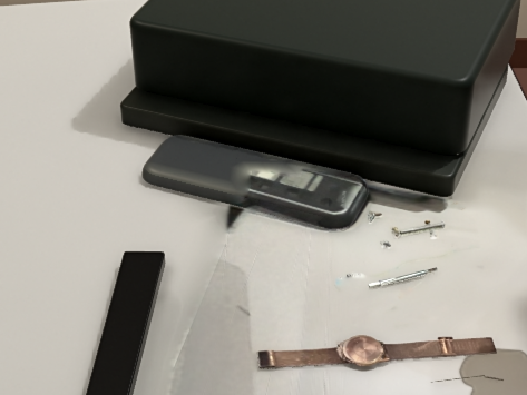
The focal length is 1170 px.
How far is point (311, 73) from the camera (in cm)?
132.6
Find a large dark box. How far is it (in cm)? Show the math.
Position in the image: (273, 72)
Edge pixels: (130, 34), (502, 90)
Apparent span = √((502 − 130)² + (90 − 34)²) = 376 px
True span ≈ 44.5 cm
Distance = focal length × true span ÷ apparent span = 1170 × 44.5 ÷ 376 = 138.5 cm
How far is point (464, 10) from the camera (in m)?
1.370
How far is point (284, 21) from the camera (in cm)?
137.8
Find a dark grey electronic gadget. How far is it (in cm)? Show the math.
Position in the image: (343, 189)
Edge pixels: (149, 157), (362, 206)
Apparent span = √((362 − 149)² + (206 − 157)²) = 219 px
True span ≈ 25.6 cm
Distance = focal length × true span ÷ apparent span = 1170 × 25.6 ÷ 219 = 136.8 cm
